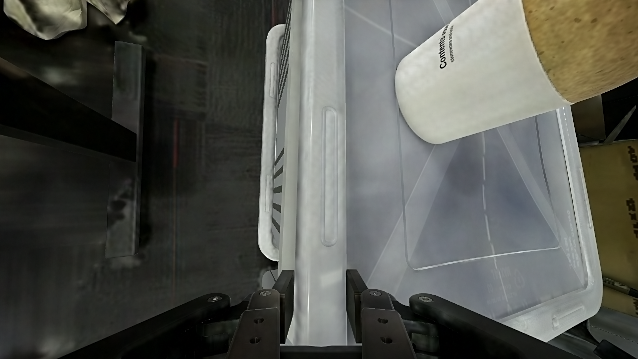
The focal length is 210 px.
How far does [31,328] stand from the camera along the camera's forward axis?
55.0 centimetres

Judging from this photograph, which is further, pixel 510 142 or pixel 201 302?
pixel 510 142

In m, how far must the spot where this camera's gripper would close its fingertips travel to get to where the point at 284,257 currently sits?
0.06

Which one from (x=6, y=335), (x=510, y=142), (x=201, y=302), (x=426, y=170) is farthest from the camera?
(x=6, y=335)

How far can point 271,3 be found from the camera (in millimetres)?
838

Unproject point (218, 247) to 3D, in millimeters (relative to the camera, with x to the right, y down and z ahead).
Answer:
(-344, 232, 713)

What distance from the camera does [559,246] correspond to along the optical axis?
0.888ft

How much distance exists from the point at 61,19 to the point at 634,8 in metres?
1.08

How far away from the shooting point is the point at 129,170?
586 mm

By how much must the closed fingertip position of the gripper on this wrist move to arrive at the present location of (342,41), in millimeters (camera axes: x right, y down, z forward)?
(16, -167, 19)

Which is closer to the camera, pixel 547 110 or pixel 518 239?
pixel 547 110

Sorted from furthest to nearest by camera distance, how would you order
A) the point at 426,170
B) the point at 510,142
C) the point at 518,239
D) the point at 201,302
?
the point at 510,142
the point at 518,239
the point at 426,170
the point at 201,302

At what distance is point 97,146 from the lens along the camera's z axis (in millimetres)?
437

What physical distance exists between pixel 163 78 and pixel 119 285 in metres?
0.66

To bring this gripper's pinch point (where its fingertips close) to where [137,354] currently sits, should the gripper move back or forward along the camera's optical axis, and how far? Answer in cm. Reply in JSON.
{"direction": "back", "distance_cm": 7.5}

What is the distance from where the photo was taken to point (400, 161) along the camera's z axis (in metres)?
0.17

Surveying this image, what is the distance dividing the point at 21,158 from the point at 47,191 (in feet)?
0.34

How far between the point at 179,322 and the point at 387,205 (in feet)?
0.44

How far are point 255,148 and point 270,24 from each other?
508mm

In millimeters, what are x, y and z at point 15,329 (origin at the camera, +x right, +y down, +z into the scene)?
(-785, 388, 540)

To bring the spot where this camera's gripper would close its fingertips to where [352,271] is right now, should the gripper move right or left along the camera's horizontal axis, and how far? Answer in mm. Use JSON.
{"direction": "right", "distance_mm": 19}

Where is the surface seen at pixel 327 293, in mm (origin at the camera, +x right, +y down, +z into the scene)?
(5, 65, 119)

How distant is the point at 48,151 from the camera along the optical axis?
1.918ft

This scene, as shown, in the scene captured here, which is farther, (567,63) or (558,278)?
(558,278)

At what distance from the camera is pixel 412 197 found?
17.2 cm

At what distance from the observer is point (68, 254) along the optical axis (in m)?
0.58

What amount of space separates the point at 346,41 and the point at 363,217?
0.14 m
